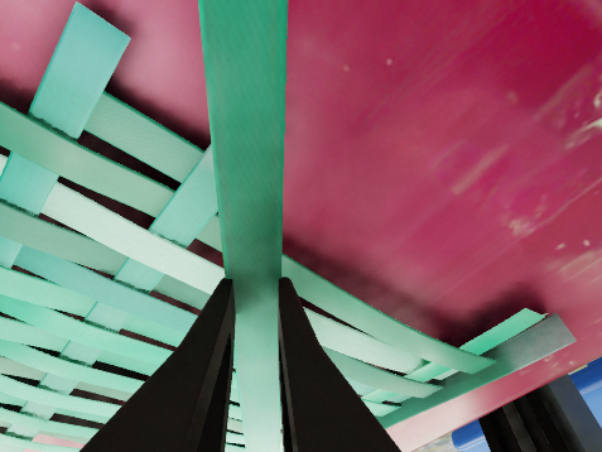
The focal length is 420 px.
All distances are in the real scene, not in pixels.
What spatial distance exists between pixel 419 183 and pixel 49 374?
0.648 ft

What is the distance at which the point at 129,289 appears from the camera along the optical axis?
6.64 inches

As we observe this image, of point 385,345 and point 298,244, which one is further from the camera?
point 385,345

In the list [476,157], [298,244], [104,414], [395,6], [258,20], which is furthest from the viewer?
[104,414]

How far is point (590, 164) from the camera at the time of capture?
15.6 centimetres

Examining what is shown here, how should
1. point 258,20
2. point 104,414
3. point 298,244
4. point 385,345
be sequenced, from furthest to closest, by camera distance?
point 104,414 > point 385,345 > point 298,244 > point 258,20

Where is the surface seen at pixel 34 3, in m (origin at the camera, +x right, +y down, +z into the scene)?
(-0.073, -0.061, 0.108)

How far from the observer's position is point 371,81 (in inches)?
5.10

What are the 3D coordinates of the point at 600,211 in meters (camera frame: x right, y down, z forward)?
(0.115, -0.006, 0.171)

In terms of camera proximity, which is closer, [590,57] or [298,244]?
[590,57]

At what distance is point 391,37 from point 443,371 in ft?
0.554

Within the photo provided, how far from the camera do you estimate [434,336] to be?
0.219 meters

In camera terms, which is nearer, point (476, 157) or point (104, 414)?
point (476, 157)

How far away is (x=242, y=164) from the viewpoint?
9.3 cm

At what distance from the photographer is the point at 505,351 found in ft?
0.725

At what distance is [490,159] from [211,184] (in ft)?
0.320

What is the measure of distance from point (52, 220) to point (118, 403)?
0.140 meters

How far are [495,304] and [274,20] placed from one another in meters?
0.178

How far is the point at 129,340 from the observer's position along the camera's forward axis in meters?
0.190

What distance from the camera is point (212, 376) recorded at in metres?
0.087

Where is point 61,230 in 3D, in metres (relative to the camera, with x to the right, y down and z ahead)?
(-0.088, 0.001, 0.148)

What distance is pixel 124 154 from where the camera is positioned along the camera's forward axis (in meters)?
0.140

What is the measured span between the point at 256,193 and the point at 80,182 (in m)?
0.074
